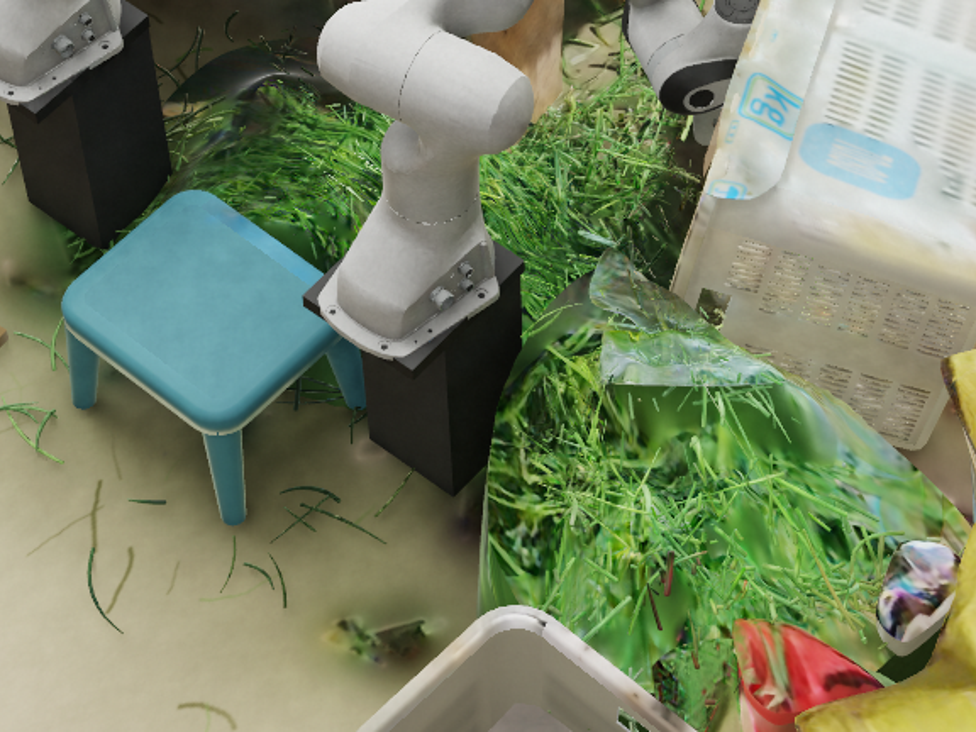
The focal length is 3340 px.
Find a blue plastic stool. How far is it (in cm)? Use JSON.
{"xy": [232, 332], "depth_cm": 408.3}
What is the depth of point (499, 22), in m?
3.69
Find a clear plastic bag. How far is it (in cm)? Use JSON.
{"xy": [629, 370], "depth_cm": 384.4}
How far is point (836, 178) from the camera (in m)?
3.89
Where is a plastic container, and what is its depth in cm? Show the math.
Position in the image: (778, 83)
Endpoints: (728, 84), (801, 107)
Apparent span = sqrt((801 - 728)^2 + (107 - 84)^2) = 77 px
True span ≈ 9.0 cm
Depth = focal length * true span / apparent span = 3340 * 9.0 / 77 = 390.4 cm
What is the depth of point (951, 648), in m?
3.70
